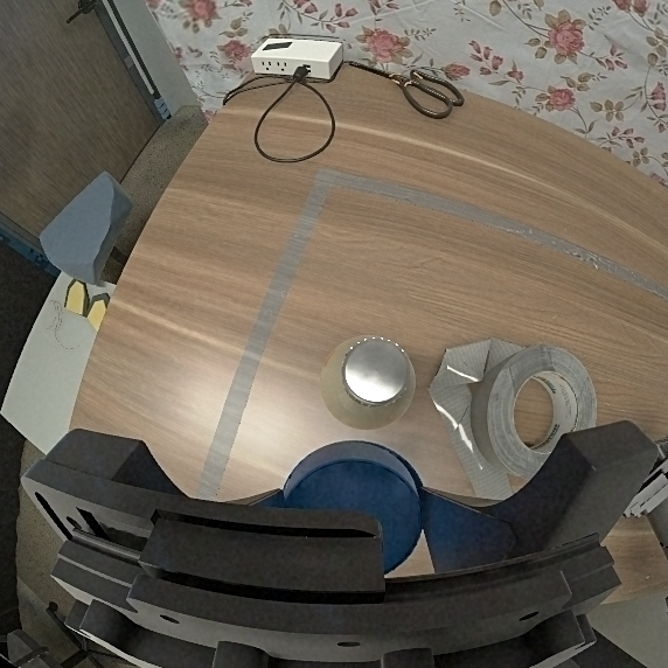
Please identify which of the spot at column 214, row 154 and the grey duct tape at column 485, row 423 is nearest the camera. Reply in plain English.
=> Of the spot at column 214, row 154 and the grey duct tape at column 485, row 423, nearest the camera position is the grey duct tape at column 485, row 423.
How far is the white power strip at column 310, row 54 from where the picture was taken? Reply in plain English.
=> The camera sees the white power strip at column 310, row 54 at a depth of 16.1 in.
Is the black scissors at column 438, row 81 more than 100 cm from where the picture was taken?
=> Nope.
